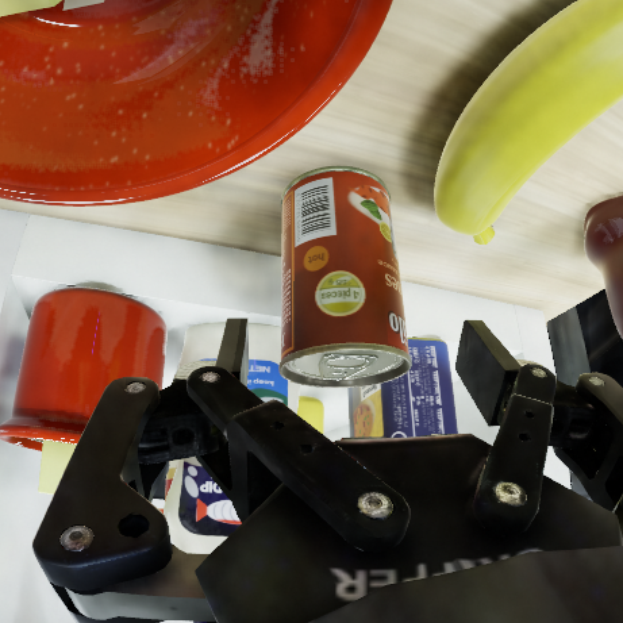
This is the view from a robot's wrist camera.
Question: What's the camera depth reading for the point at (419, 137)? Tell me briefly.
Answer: Approximately 17.8 cm.

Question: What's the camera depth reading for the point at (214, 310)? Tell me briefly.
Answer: Approximately 23.6 cm.

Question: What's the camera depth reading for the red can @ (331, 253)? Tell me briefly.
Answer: Approximately 17.6 cm.

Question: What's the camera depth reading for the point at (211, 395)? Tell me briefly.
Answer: Approximately 10.5 cm.

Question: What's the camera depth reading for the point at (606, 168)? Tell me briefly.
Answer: Approximately 18.9 cm.

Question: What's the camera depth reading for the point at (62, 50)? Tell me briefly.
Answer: Approximately 11.8 cm.

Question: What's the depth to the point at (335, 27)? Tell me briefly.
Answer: Close to 8.3 cm.

